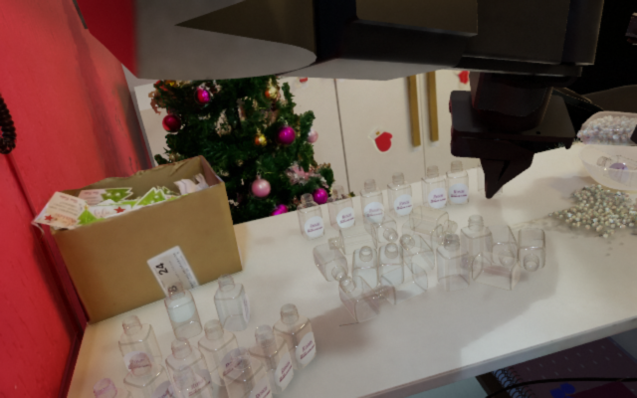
Prompt: Please tell me whether the point at (x=243, y=99) or the point at (x=170, y=205) is farther from the camera.
Response: point at (x=243, y=99)

Prompt: Do you think the point at (x=105, y=204) or the point at (x=216, y=157) is closer to the camera?
Response: point at (x=105, y=204)

Prompt: is the point at (x=78, y=9) behind the point at (x=255, y=122) depth-wise
Answer yes or no.
Response: No

